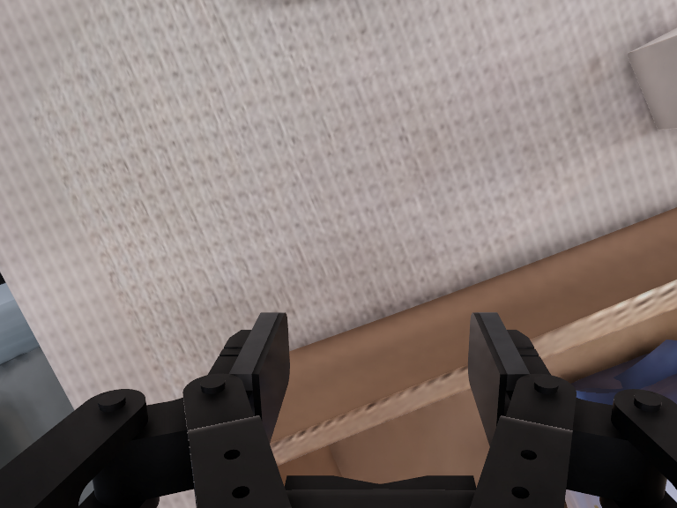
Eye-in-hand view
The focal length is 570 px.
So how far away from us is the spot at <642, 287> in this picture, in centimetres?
~20.5 cm
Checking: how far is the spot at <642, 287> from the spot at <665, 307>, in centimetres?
~1.1 cm
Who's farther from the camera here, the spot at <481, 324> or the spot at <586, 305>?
the spot at <586, 305>
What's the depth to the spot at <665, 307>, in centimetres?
~19.8 cm
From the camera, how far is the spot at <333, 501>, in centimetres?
~8.8 cm
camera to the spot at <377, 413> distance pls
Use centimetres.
~21.1 cm
